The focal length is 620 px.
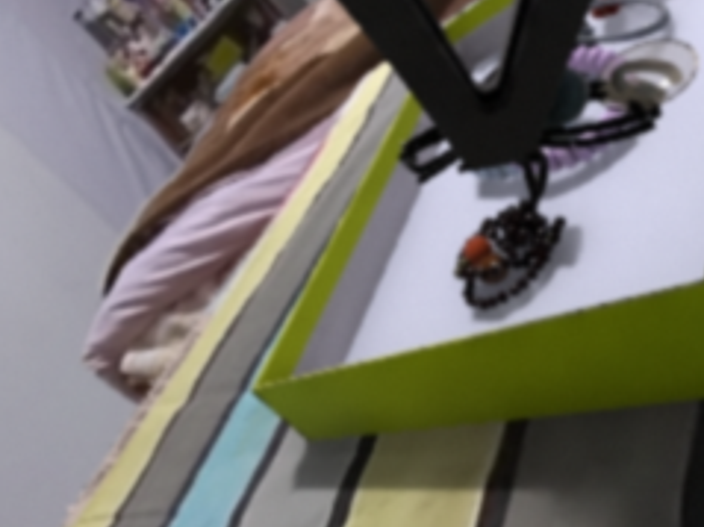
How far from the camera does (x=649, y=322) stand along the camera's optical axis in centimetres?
13.4

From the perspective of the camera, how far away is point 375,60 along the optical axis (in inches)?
33.38

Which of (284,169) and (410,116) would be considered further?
(284,169)

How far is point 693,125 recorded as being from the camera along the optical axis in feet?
0.715

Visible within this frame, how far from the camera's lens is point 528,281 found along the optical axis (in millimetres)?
208

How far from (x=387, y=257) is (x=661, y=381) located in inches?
6.31

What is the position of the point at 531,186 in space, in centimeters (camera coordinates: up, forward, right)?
(2.4, 21.0, 5.7)

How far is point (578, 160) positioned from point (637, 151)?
0.019 metres

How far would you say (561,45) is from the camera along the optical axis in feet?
0.428

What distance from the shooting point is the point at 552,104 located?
141mm

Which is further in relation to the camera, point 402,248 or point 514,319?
point 402,248

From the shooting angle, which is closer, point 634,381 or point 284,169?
point 634,381

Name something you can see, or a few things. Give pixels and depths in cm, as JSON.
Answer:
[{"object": "dark beaded accessory", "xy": [522, 219], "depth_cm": 21.8}, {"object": "black hair tie", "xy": [631, 89], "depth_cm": 14.1}, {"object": "brown blanket", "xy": [325, 54], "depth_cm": 88.4}]

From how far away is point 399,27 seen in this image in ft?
0.414

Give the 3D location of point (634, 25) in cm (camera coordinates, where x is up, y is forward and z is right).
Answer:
(10.6, 30.1, 12.5)

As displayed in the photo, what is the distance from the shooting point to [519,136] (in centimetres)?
14.5

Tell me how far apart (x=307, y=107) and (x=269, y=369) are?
23.07 inches

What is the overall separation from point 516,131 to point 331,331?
0.435ft
